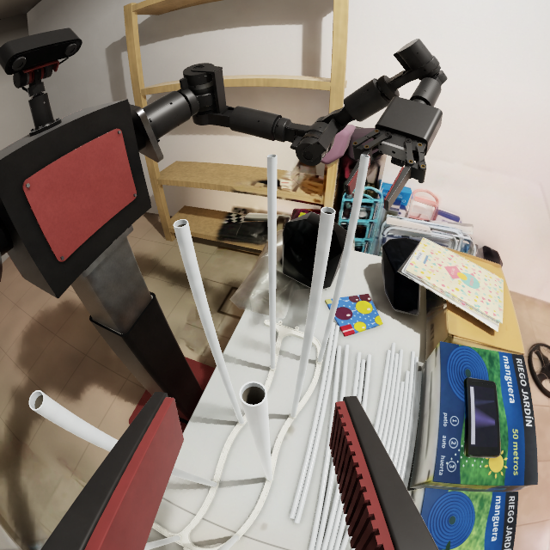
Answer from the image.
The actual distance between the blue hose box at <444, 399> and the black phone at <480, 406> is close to 3 inches.
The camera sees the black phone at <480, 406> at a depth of 16 inches.
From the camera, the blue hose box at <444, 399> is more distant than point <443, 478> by 4 inches.
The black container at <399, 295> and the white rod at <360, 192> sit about 18 inches from each other.
